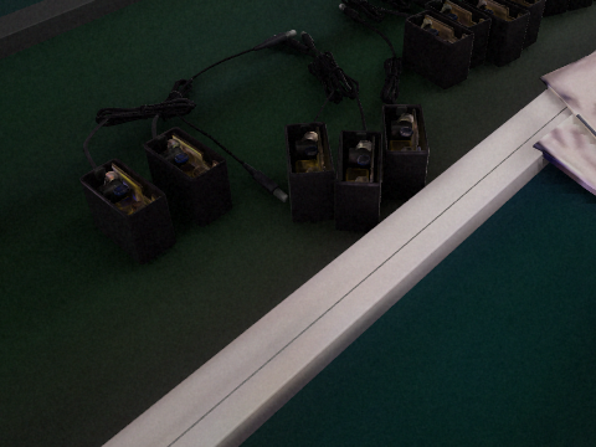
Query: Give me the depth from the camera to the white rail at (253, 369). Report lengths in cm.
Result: 32.4 cm from the camera.
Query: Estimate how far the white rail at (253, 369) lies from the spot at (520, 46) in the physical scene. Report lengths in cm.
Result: They're about 35.7 cm apart.
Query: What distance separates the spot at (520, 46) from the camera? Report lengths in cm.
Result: I'd estimate 53.3 cm.
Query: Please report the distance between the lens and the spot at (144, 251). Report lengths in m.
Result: I'd estimate 0.389 m.
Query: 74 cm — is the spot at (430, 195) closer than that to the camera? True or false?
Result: True.
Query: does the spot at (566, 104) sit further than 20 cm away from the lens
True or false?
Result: True.
